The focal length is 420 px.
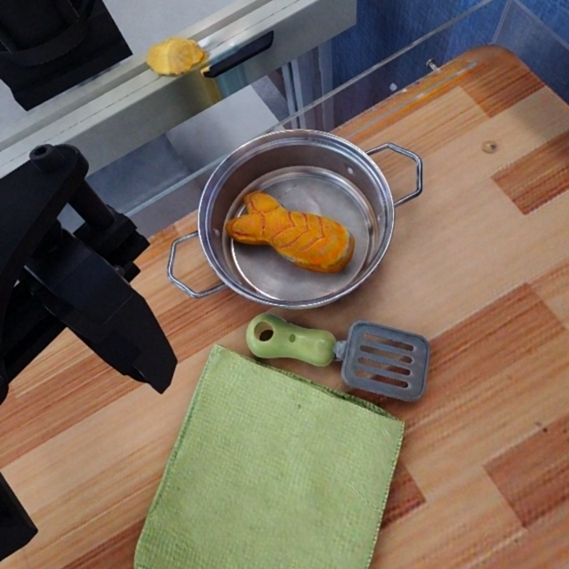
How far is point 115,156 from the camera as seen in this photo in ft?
1.092

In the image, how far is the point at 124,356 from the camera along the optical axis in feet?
0.350

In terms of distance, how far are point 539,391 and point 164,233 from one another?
0.223 metres

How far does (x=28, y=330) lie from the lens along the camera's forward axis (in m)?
0.092

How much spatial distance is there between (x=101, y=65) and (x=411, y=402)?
0.314 m

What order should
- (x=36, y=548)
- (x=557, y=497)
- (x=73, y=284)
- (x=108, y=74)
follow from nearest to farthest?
(x=73, y=284), (x=557, y=497), (x=36, y=548), (x=108, y=74)

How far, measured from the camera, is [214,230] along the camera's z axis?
0.232m

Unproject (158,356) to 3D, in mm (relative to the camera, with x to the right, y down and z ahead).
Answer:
(-36, 20, 119)

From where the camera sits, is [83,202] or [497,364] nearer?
[83,202]

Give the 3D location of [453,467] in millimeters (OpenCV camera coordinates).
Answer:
(80, 87, 199)

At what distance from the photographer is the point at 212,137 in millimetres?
735

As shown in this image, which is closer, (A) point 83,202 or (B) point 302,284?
(A) point 83,202

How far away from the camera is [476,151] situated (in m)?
0.249

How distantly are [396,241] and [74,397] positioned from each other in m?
0.201

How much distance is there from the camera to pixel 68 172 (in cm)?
8.3

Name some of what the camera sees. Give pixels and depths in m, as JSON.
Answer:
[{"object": "green handled utensil", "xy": [315, 344], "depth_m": 0.210}]

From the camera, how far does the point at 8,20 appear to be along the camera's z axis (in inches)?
10.20

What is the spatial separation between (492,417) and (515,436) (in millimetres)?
12
